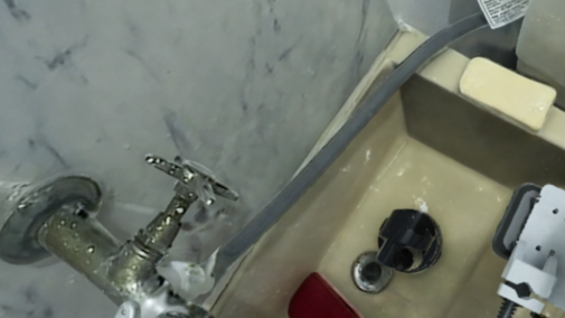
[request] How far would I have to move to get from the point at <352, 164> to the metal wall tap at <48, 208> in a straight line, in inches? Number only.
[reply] 14.7
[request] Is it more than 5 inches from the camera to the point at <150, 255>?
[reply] Yes
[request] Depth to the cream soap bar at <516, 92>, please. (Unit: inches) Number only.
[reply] 17.7
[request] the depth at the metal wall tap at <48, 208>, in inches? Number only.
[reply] 11.4
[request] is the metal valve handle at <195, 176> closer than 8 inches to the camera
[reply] No
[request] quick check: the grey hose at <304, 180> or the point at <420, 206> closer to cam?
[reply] grey hose at <304, 180>
